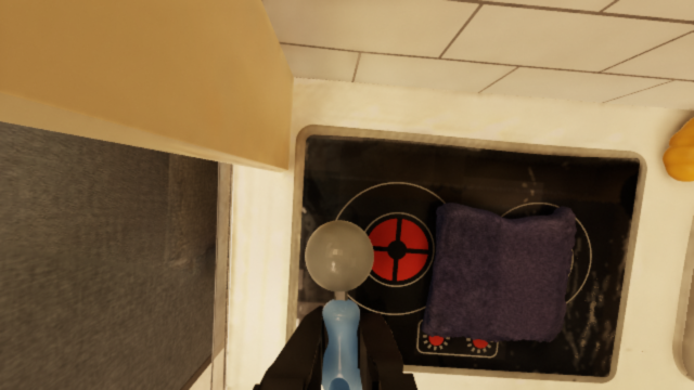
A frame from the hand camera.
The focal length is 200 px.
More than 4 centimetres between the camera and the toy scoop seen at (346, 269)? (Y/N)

Y

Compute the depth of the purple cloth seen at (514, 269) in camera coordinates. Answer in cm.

Approximately 14.6 centimetres

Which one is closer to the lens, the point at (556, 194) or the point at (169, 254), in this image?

The point at (556, 194)

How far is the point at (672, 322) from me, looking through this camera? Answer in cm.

Approximately 16.9 centimetres

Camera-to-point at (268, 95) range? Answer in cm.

Approximately 10.5 centimetres

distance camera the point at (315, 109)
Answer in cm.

Approximately 15.6 centimetres

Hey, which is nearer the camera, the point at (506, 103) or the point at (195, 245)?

The point at (506, 103)

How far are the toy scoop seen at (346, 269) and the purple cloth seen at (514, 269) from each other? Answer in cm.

Approximately 13.6 centimetres

